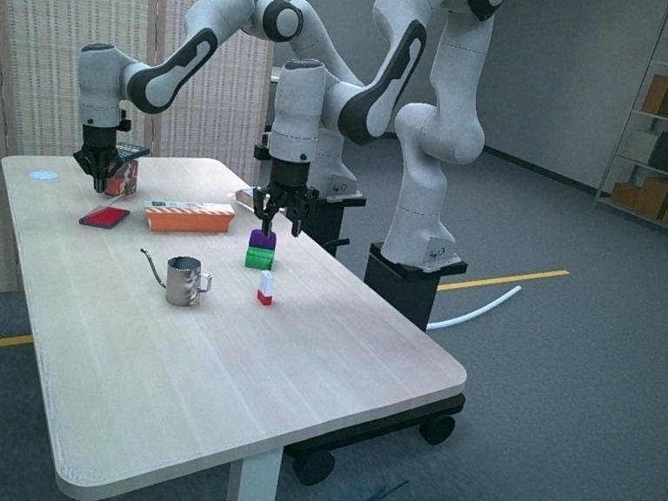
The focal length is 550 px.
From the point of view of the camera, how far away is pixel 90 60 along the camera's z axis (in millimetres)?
1205

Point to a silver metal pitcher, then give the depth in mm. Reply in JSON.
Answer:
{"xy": [177, 283], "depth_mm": 1049}

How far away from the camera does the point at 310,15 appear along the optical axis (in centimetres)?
148.5

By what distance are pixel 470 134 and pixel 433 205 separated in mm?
205

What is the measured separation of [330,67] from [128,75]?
0.583 metres

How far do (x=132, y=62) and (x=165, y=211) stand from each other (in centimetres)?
35.8

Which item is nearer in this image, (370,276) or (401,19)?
(401,19)

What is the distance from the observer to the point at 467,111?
4.032ft

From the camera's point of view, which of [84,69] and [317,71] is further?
[84,69]

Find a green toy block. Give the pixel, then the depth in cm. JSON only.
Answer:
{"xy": [256, 254], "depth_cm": 126.8}

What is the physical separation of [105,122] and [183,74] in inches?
8.32

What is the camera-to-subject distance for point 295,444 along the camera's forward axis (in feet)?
5.136

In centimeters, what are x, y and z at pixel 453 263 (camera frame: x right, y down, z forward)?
(31.6, 3.3, 144.2)

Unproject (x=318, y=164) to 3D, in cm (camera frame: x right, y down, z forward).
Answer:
(-4.8, -27.3, 173.6)

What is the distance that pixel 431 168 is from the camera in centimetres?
134.4

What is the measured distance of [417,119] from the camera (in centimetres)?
130.1

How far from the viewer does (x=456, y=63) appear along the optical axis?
3.973ft

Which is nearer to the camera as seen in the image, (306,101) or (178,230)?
(306,101)

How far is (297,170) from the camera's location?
102.9cm
